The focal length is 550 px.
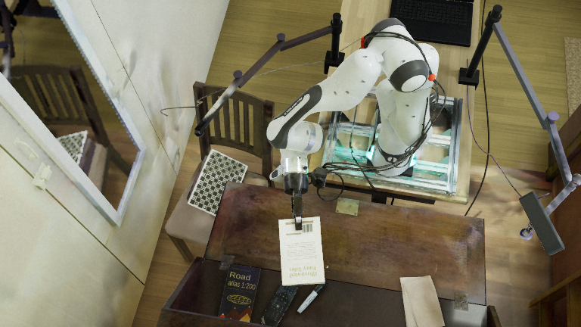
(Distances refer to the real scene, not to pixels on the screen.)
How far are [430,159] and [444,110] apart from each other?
227 millimetres

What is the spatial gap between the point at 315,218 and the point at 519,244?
4.962 ft

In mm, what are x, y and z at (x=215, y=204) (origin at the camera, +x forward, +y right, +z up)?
(2351, -318, -176)

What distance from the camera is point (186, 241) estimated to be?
9.176 ft

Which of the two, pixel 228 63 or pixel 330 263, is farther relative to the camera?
pixel 228 63

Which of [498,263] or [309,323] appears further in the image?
[498,263]

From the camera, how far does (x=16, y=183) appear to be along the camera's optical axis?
1537 millimetres

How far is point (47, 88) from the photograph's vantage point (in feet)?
5.221

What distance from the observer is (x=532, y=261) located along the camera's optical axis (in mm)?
2694

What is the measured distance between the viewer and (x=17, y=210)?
1567 millimetres

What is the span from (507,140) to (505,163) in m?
0.147

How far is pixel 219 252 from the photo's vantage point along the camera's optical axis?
193.4 centimetres

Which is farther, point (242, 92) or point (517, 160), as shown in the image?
point (517, 160)

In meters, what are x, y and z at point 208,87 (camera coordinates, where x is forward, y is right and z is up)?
(2.178, -0.325, 0.301)

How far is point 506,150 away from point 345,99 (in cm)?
179.0

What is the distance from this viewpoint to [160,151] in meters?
2.657

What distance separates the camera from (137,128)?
2.330m
